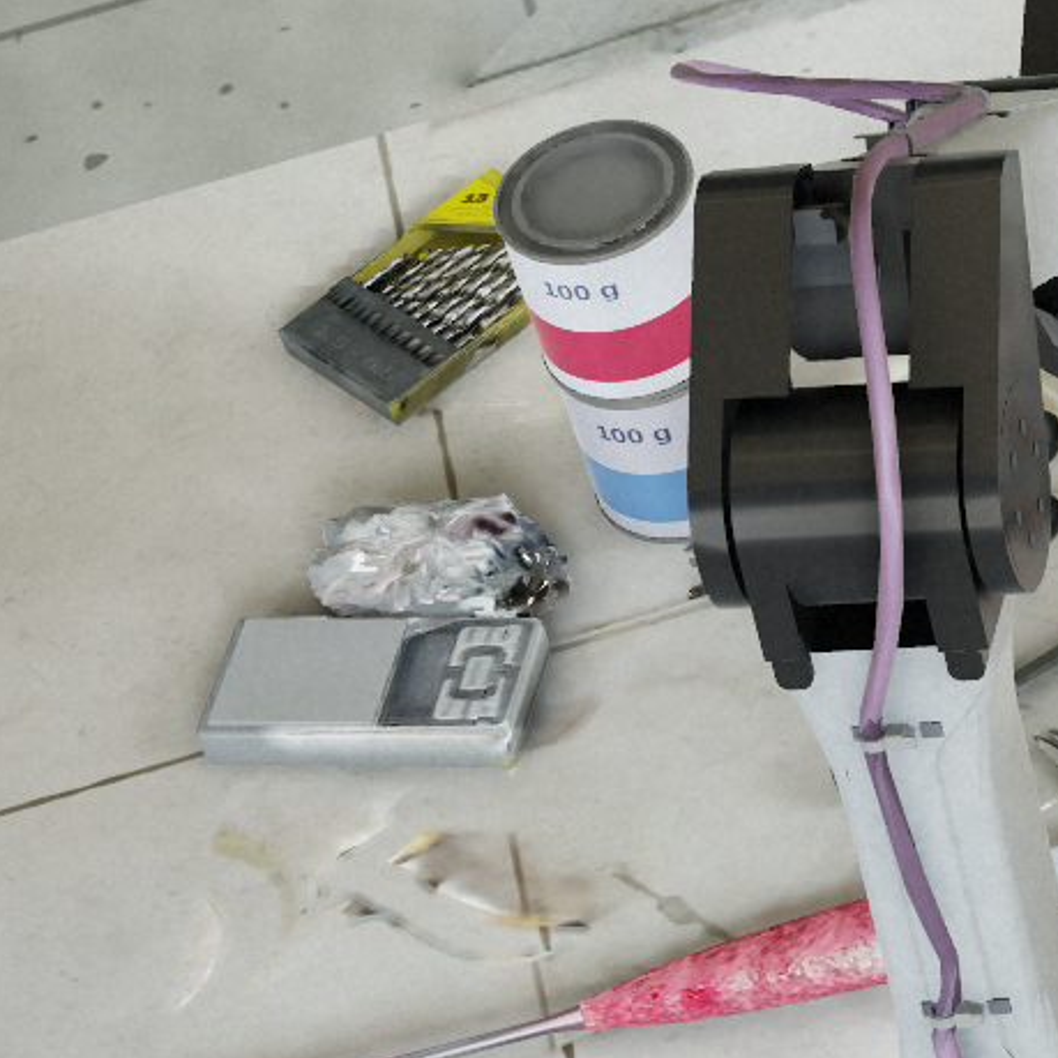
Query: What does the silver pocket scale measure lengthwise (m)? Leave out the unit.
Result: 0.12
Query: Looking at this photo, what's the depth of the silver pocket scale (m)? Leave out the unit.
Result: 2.61
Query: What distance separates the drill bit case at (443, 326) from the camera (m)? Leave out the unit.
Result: 2.75
